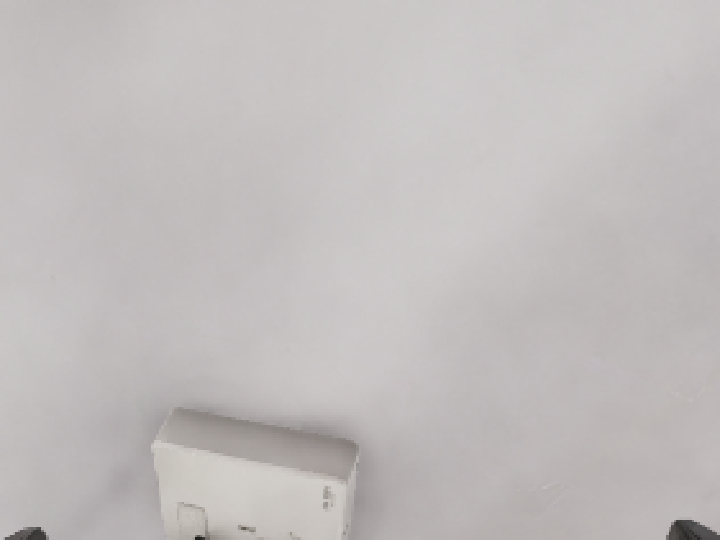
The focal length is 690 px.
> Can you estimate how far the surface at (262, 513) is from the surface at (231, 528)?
Somewhere around 0.8 inches.
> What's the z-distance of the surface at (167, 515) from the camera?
The camera is 11.7 inches from the surface at (167, 515).
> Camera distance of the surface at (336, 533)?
I'd estimate 11.1 inches.
